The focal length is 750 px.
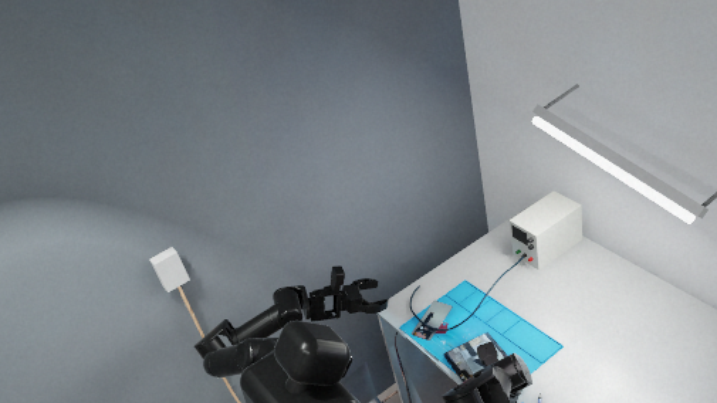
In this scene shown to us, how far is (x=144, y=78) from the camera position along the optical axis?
6.890 ft

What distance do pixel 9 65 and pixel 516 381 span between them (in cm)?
146.8

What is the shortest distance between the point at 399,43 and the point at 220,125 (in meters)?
0.697

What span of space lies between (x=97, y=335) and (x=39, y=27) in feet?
3.127

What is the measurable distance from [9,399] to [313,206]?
1.116 metres

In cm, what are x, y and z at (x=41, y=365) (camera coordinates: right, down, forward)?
(-94.8, 49.2, 226.4)

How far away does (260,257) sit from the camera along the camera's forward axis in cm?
258.4

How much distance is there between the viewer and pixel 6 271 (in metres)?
2.090

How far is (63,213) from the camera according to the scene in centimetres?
211.8

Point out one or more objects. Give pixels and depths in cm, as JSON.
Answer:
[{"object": "opened tablet", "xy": [457, 359], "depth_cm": 229.3}, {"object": "silicone work mat", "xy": [464, 298], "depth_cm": 250.1}]

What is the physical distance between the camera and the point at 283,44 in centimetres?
231.0

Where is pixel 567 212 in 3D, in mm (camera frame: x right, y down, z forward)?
(711, 36, 2513)

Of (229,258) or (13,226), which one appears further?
(229,258)

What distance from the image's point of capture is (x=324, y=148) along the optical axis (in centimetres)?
255.8

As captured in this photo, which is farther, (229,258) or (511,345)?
(229,258)

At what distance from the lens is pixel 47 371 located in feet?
7.488

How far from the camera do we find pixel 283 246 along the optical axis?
103.27 inches
